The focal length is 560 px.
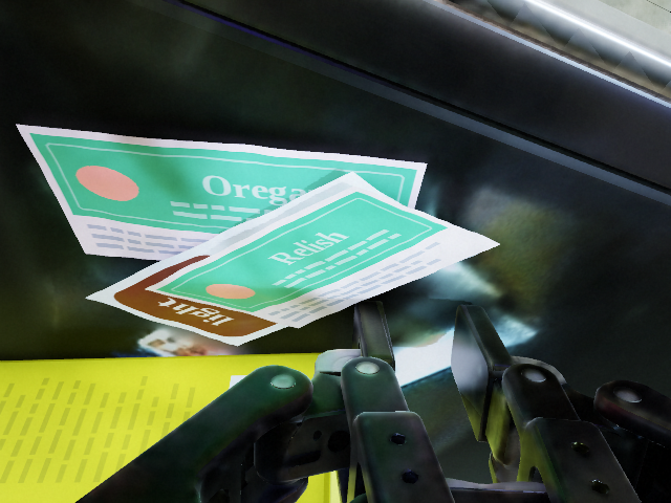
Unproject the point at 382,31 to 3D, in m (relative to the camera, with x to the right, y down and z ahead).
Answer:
(0.009, -0.043, 0.109)

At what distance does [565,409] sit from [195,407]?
0.11 m

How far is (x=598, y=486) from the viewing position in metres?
0.09

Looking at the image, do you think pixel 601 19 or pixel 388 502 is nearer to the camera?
pixel 388 502

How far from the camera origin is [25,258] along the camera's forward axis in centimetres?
15.7

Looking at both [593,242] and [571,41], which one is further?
[593,242]

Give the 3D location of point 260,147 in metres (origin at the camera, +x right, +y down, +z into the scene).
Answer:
(-0.017, -0.024, 0.127)

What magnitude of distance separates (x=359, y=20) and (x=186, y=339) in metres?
0.12

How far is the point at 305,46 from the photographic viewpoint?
0.367 feet

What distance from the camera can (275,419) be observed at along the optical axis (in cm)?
10.7

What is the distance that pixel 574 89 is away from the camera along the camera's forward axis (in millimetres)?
118

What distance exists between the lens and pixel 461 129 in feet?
0.41

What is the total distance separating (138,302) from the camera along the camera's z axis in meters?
0.16

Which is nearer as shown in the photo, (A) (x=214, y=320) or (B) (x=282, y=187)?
(B) (x=282, y=187)

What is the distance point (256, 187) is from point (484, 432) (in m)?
0.08

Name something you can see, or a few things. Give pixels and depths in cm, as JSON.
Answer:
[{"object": "packet", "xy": [317, 264], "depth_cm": 14.4}]

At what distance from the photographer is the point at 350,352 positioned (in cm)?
14.1
